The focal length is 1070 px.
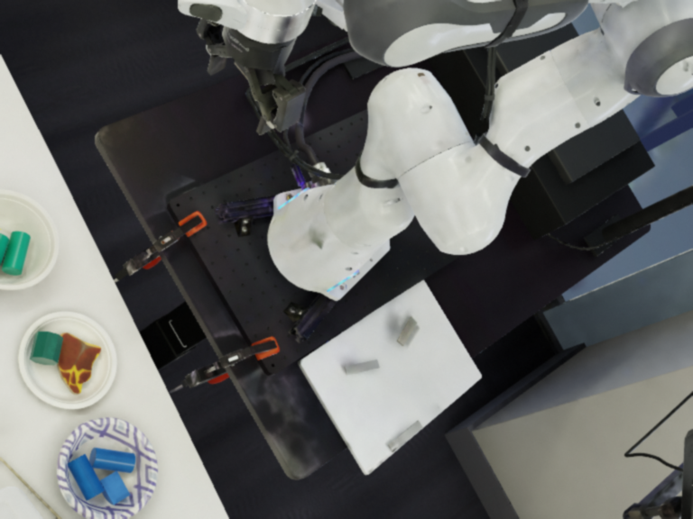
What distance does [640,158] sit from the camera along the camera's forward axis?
210.3cm

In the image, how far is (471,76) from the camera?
194.7 cm

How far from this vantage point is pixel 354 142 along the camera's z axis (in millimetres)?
1831

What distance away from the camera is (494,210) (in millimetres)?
1351

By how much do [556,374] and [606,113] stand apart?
5.704 feet

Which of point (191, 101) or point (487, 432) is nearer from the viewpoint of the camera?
point (191, 101)

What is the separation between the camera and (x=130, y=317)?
168.0 centimetres

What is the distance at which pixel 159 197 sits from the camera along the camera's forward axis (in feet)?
5.282

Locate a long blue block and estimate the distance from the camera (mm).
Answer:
[105,458], 1552 mm

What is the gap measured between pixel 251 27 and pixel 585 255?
1.191 meters

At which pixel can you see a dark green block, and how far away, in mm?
(43, 347), 1548 mm

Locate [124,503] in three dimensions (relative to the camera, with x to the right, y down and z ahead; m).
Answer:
(-0.321, 0.353, 1.555)

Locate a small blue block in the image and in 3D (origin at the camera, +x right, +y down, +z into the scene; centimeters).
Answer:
(114, 488), at (-33.7, 33.3, 155.7)

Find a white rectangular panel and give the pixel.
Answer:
[422,359]

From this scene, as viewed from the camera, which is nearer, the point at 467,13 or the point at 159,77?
the point at 467,13

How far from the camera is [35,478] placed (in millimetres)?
1522

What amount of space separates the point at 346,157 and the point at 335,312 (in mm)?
281

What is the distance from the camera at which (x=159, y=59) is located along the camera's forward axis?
2.782 metres

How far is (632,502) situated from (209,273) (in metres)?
1.355

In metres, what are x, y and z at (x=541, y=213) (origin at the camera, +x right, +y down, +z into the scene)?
(0.356, -0.085, 1.958)

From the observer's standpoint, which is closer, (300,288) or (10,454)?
(10,454)
